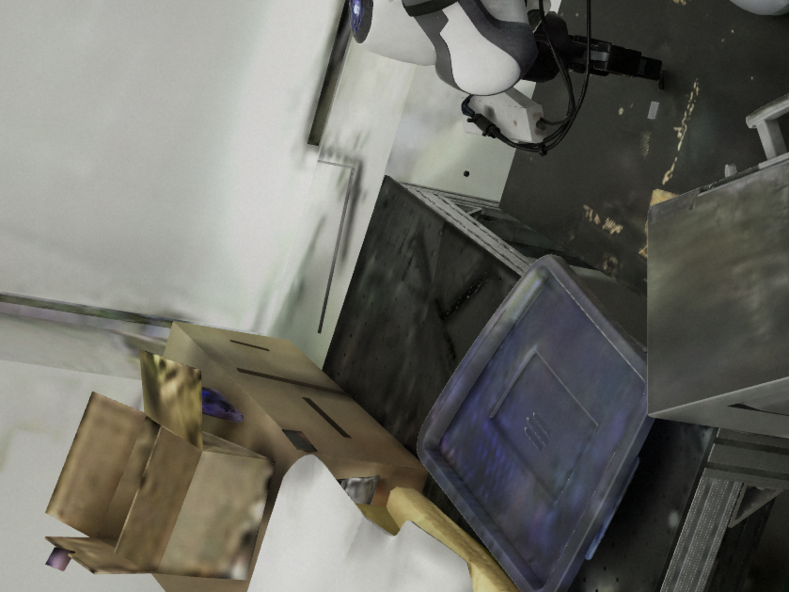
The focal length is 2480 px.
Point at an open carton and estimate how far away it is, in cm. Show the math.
Location: (142, 461)
Endpoints: (139, 574), (189, 366)
Span in the image = √((189 − 139)² + (574 − 366)²) = 214 px
True span ≈ 23.4 cm
Depth = focal length × true span / span in the image = 2480 × 23.4 / 214 = 271.2 cm
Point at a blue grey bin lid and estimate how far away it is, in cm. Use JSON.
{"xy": [501, 438], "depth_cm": 256.7}
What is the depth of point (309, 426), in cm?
279.4
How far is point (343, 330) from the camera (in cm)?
301.1
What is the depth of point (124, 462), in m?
2.852
